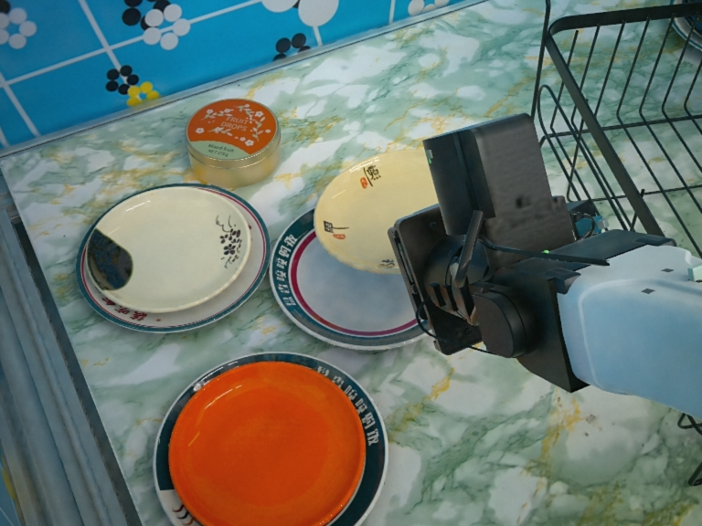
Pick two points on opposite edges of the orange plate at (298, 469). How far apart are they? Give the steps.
True size ≈ 15.1 cm
Edge pixels: (169, 443), (365, 443)
Apparent size = 365 - 169 = 196 px
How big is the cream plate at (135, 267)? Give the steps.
True size ≈ 15.1 cm
Edge pixels: (87, 269), (249, 229)
Apparent size = √((249 - 87)² + (269 - 229)²) = 167 px
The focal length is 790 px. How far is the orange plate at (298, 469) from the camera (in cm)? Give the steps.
Distance = focal length × true size / apparent size = 790 × 15.1 / 196 = 60.9 cm
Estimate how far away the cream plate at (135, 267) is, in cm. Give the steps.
Distance = focal length × true size / apparent size = 790 × 15.1 / 167 = 71.4 cm
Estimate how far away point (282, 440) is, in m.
0.626
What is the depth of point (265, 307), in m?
0.722
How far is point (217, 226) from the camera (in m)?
0.768
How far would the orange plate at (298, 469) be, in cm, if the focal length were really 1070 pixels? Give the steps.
Distance = focal length × true size / apparent size = 1070 × 15.1 / 196 = 82.4 cm
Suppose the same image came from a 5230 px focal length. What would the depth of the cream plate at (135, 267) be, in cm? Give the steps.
Distance = focal length × true size / apparent size = 5230 × 15.1 / 167 = 472.9 cm
